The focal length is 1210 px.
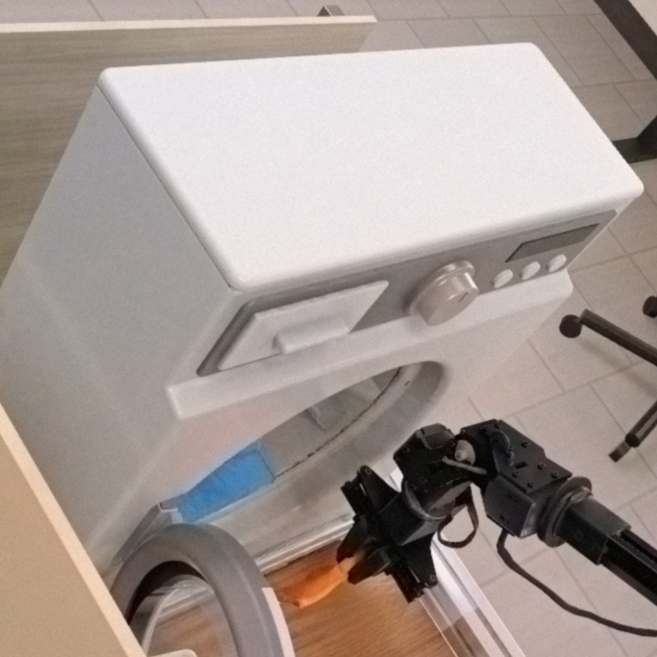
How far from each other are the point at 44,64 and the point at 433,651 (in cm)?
61.8

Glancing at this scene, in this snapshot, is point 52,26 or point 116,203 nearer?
point 116,203

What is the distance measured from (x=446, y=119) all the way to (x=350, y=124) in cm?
8.3

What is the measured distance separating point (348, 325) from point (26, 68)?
404 millimetres

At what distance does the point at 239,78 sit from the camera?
2.257ft

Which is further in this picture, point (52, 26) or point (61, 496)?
point (52, 26)

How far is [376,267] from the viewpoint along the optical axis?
0.678 metres

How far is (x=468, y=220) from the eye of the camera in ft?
2.345

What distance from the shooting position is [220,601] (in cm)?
66.5

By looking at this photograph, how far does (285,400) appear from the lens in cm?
72.9

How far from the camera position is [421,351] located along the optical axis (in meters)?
0.804

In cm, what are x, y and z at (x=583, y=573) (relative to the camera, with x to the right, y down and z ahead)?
(54.7, 52.6, 253.8)

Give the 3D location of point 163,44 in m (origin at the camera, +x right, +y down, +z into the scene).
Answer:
(-0.136, -0.235, 1.033)

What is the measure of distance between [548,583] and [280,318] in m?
1.968

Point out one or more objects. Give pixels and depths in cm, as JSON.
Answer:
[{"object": "washing machine soap drawer", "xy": [302, 328], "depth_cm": 66.7}, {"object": "washing machine dial", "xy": [447, 299], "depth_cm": 73.0}, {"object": "orange cloth", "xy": [309, 595], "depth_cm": 86.7}]

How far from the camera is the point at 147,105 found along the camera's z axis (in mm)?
636

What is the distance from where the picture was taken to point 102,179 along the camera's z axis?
0.656 m
